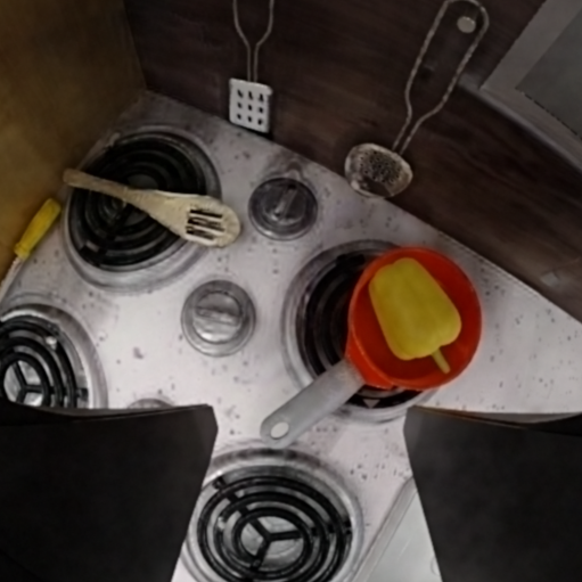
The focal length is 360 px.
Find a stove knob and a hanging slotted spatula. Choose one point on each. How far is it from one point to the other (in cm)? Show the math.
Stove knob: pixel (213, 317), depth ≈ 22.2 cm
Hanging slotted spatula: pixel (234, 107), depth ≈ 24.4 cm
Offset across the image ≈ 15.0 cm
Depth offset = 24.4 - 22.2 = 2.2 cm
Straight-line distance = √(offset across the image² + depth offset²) = √(15.0² + 2.2²) = 15.2 cm
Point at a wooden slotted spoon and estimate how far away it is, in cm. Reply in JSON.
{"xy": [152, 203], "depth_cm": 23.4}
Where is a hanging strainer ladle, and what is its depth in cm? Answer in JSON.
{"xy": [380, 188], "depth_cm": 25.7}
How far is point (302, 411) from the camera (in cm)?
18.5
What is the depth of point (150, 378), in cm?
22.4
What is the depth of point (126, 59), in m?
0.236
